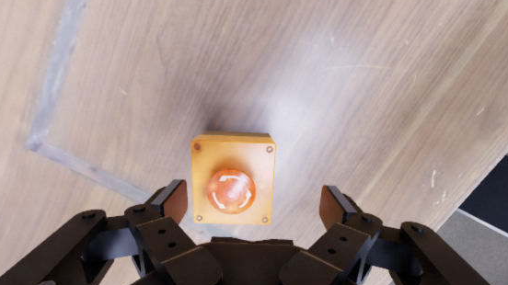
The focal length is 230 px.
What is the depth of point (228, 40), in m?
0.226
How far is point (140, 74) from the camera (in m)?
0.233
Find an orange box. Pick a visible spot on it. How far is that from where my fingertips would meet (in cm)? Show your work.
Where the fingertips would meet: at (253, 192), depth ~ 15.4 cm
Orange box: at (230, 193), depth ~ 18.2 cm
Ahead = object depth - fingertip depth = 18.2 - 15.4 = 2.8 cm
Right of the fingertips ~ -1.8 cm
Down from the fingertips ~ 0.3 cm
Total distance = sqrt(ahead**2 + right**2 + down**2) = sqrt(2.8**2 + (-1.8)**2 + 0.3**2) = 3.3 cm
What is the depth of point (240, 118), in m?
0.247
